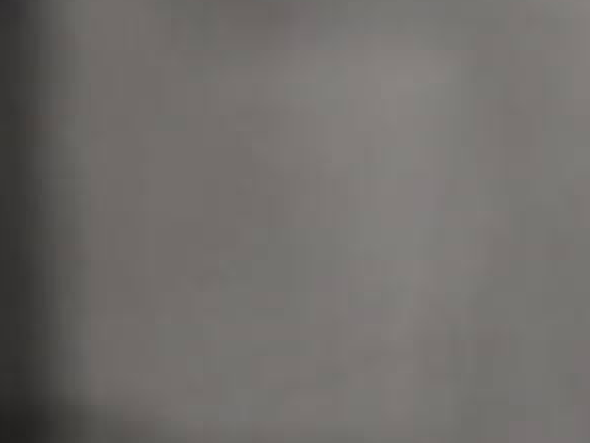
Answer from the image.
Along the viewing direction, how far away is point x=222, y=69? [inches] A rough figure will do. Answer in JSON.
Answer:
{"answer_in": 4}
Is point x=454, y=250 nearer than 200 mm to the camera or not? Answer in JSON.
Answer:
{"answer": true}
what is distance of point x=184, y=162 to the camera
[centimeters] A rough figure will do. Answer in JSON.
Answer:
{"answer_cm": 9}
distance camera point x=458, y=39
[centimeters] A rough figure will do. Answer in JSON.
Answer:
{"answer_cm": 9}
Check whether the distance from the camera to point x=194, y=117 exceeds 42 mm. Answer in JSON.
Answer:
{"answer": true}
